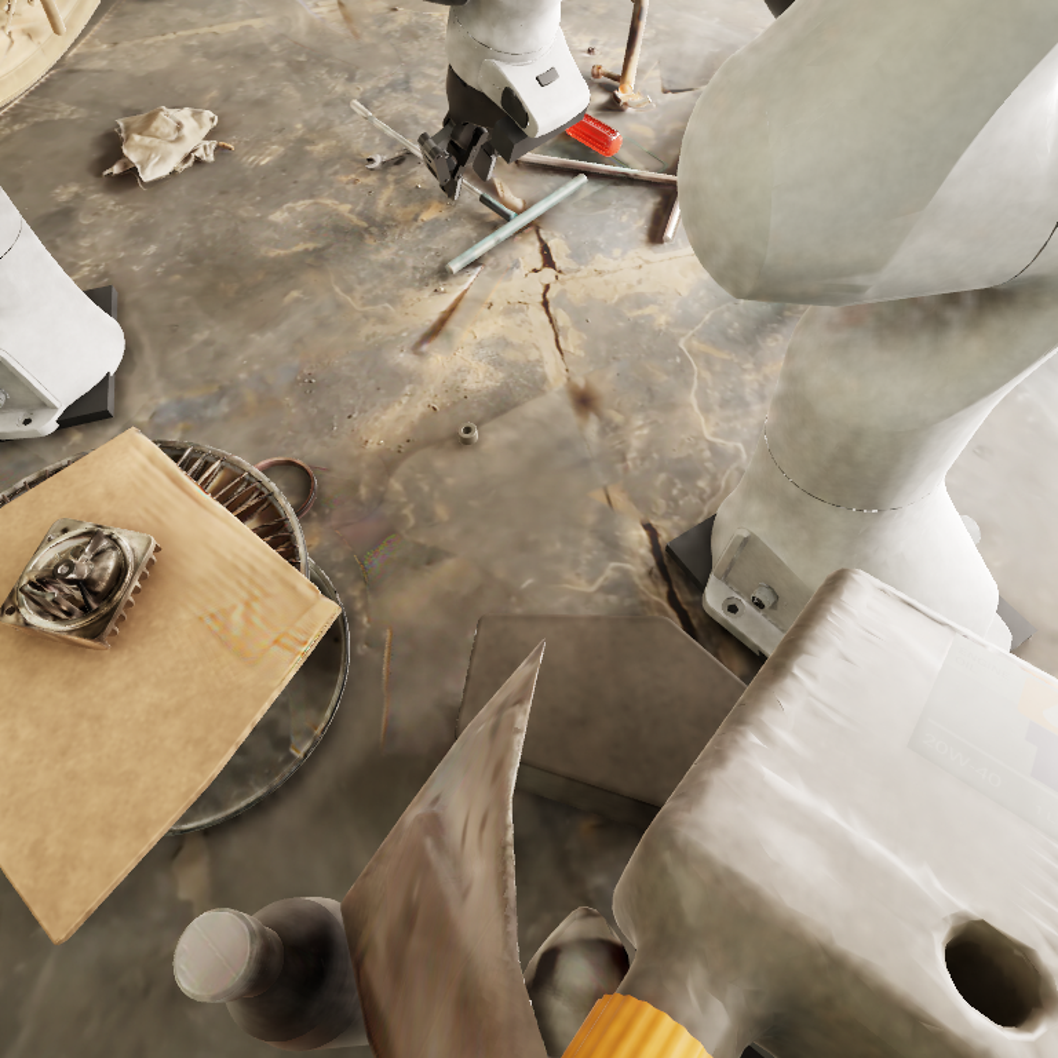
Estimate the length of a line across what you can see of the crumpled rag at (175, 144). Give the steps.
Real span ≈ 10.5 cm
Edges: (122, 142), (216, 147)
Apparent span = √((216 − 122)² + (147 − 142)²) = 94 px
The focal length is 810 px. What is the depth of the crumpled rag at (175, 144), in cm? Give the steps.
Distance from the camera = focal length × real span / apparent span = 810 × 10.5 / 94 = 90.5 cm
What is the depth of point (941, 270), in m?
0.316
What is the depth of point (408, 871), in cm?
31.0
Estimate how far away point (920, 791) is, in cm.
23.9
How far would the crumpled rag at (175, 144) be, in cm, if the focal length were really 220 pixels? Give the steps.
Distance from the camera = focal length × real span / apparent span = 220 × 10.5 / 94 = 24.6 cm
